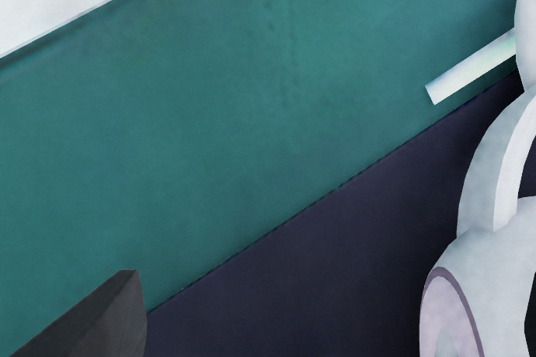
Euclidean distance to the spot at pixel 404,271 from fingertips: 11.9cm
end effector lateral offset to the spot at pixel 422,167: 3.6cm to the right
gripper advance to level with the spot at pixel 422,167: 11.2cm
